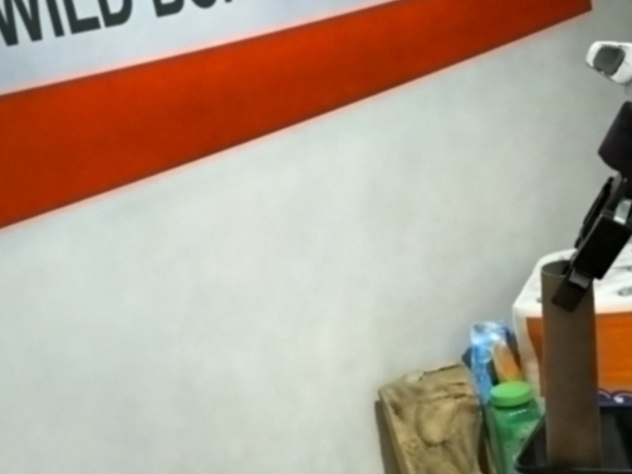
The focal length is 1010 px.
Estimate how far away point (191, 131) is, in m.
1.370
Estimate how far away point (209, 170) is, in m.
1.397
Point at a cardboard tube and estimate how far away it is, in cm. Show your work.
Pixel: (566, 343)
Opposite edges: (544, 366), (597, 363)
Size in the image = √((597 - 544)² + (366 - 363)²) = 53 px
Actual size ≈ 4.6 cm
Distance from the camera = focal length × actual size / size in the image = 1010 × 4.6 / 53 = 87.7 cm
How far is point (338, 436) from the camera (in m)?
1.597
